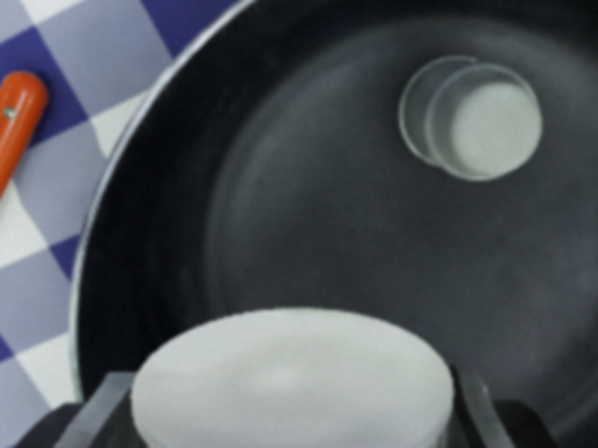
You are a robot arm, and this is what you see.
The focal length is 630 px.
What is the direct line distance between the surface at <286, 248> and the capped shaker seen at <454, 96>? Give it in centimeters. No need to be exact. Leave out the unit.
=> 11
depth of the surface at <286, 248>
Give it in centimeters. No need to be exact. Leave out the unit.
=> 28
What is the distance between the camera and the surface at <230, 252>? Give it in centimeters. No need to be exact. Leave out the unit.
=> 28
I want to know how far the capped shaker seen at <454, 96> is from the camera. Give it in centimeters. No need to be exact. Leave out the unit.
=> 20
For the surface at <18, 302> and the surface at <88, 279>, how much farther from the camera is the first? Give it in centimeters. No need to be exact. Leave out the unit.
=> 11
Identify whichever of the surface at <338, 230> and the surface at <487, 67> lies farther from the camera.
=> surface at <338, 230>
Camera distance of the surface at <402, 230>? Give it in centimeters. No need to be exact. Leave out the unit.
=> 28
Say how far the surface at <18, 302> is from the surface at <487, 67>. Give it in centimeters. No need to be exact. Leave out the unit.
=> 23
